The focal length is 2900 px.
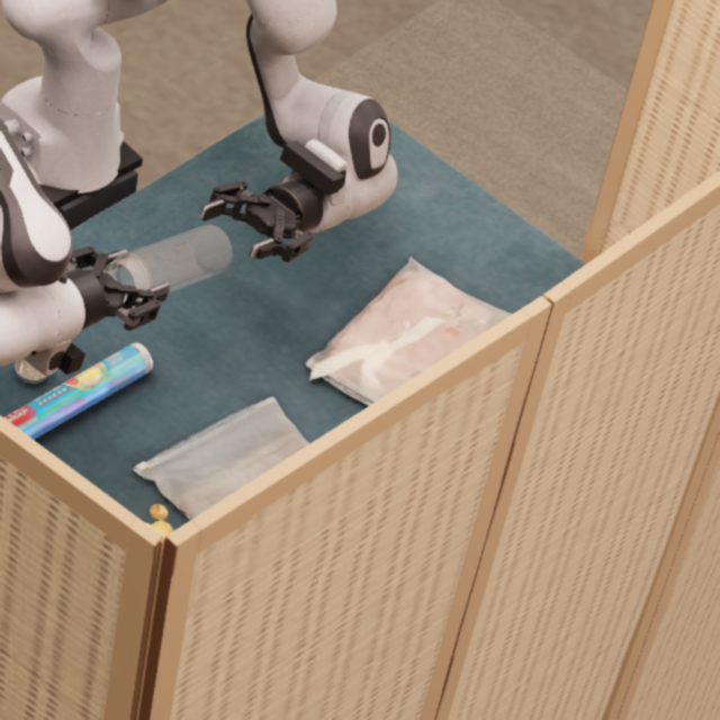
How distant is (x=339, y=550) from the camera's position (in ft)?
9.44

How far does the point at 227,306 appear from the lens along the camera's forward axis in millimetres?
4147

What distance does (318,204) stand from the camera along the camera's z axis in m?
3.95

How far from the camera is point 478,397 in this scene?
289.3 cm

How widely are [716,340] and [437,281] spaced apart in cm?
92.3

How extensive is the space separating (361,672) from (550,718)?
2.300ft

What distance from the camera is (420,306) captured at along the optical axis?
164.17 inches

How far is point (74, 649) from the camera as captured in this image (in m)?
2.78

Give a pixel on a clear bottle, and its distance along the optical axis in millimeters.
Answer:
(195, 244), 3773 millimeters

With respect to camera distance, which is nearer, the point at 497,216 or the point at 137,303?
the point at 137,303

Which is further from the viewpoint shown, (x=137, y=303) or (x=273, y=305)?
(x=273, y=305)

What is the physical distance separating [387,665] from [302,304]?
3.579 feet

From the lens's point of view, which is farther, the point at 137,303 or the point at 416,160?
the point at 416,160

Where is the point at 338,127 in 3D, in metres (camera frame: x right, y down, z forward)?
(-0.030, -0.318, 3.970)

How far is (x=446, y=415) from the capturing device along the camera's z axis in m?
2.86

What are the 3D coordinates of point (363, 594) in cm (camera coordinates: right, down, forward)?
(0.4, 24.2, 299.3)

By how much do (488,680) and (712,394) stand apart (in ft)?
1.42

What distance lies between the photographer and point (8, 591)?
2.80m
